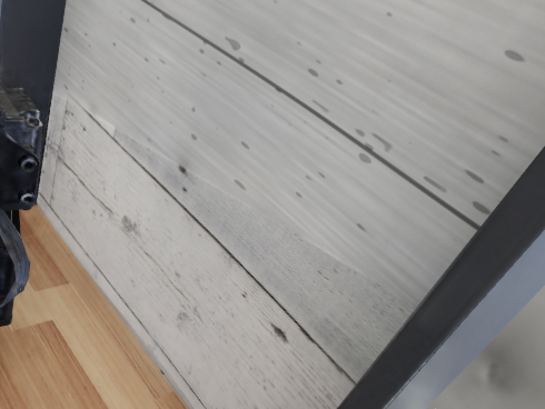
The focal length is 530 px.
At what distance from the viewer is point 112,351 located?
346 millimetres

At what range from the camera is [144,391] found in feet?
1.079

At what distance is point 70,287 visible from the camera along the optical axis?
380 mm

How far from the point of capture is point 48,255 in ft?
1.312

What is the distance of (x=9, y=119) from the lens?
14.6 cm

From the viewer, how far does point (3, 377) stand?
29.2cm

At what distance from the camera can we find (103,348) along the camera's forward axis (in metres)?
0.345

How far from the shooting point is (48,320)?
0.344 meters
